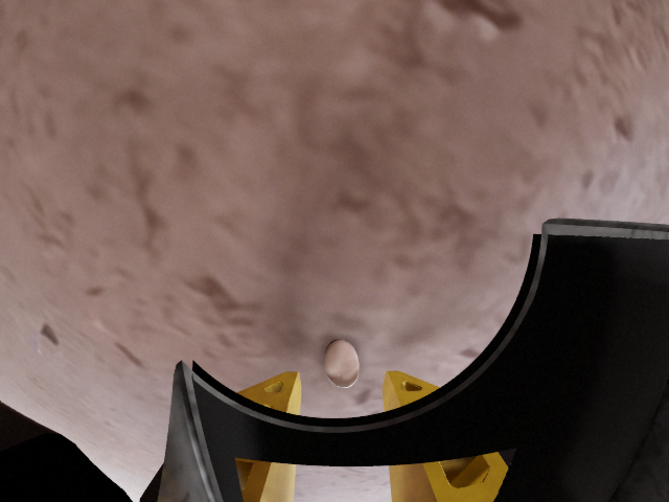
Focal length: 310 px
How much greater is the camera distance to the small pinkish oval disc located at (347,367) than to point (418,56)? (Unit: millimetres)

Roughly 47 mm

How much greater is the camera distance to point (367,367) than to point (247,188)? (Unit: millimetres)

Roughly 36 mm

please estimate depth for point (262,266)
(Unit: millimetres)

Roughly 94 mm

